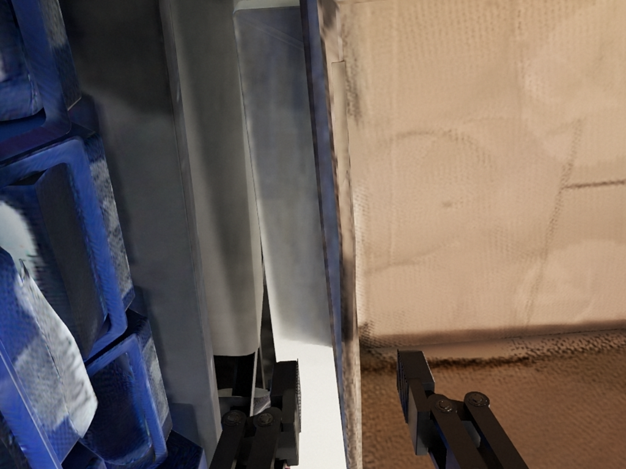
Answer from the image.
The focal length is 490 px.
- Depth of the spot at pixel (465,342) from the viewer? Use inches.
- 13.9 inches
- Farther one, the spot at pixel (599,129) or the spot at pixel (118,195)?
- The spot at pixel (118,195)
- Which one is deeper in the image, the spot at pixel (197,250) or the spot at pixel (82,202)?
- The spot at pixel (197,250)
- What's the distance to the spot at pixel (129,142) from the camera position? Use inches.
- 11.3 inches
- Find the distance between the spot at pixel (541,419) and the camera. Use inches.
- 11.9 inches
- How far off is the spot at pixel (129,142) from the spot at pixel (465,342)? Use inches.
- 10.4 inches
